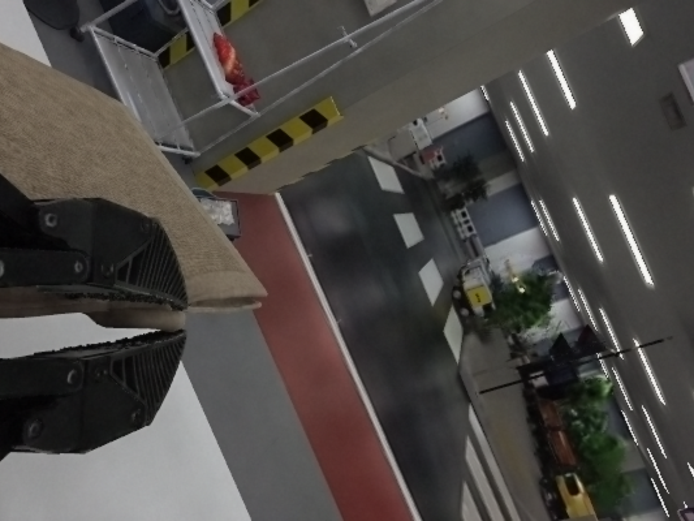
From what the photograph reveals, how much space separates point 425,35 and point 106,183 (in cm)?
192.2

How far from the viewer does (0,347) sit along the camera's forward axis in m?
0.39

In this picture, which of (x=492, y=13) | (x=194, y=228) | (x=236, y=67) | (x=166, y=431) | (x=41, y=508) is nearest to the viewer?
(x=194, y=228)

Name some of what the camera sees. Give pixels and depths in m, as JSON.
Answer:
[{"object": "snack bag", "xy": [228, 61], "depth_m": 1.866}, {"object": "rack", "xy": [195, 22], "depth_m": 1.825}]

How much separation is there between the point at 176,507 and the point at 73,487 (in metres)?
0.12

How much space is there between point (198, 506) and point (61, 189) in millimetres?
451

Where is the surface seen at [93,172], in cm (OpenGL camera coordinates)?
(-12.3, 4.2, -21.7)

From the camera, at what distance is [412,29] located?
1874 mm

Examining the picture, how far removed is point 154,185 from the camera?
258 mm

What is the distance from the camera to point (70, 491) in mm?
396

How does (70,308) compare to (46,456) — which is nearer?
(70,308)

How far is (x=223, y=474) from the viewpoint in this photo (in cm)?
56.0

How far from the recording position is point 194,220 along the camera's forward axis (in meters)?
0.26

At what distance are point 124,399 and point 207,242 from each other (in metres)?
0.13

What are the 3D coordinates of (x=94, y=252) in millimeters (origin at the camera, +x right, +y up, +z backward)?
(-70, 2, -124)

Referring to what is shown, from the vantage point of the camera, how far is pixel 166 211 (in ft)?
0.80

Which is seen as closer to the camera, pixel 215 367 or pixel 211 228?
pixel 211 228

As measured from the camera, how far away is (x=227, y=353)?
76.09 inches
